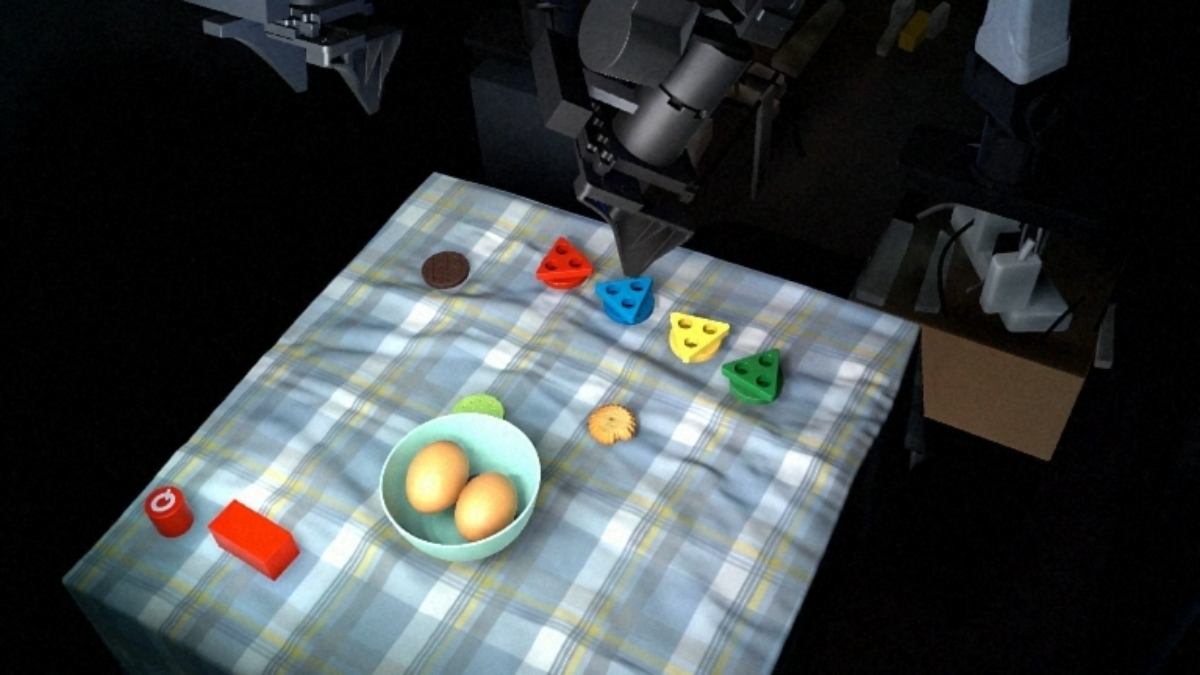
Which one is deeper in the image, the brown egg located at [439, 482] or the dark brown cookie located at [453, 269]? the dark brown cookie
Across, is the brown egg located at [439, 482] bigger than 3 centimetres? yes
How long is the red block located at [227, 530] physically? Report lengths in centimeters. 6.5 centimetres
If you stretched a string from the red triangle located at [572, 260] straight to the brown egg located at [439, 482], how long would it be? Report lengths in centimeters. 28.2 centimetres
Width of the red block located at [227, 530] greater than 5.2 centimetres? no
